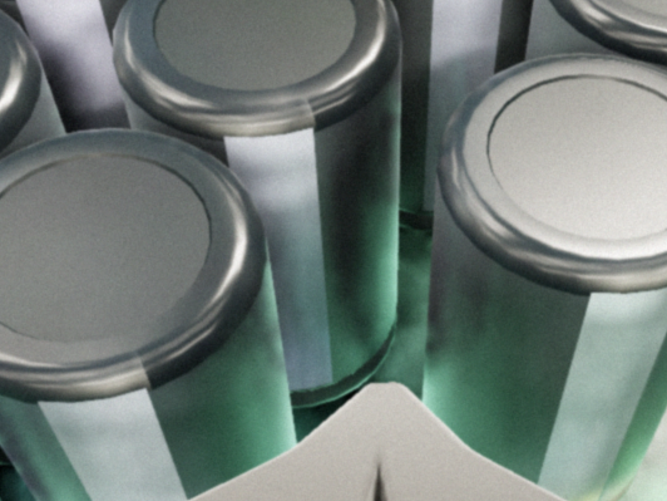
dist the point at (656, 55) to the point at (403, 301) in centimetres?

7 cm.

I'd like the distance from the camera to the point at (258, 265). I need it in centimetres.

11 cm.

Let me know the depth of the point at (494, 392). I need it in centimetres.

12 cm.

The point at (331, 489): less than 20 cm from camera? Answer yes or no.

Yes.

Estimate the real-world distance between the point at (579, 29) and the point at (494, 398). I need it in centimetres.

5 cm.

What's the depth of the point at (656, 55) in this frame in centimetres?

12 cm.

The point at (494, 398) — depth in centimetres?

13 cm.

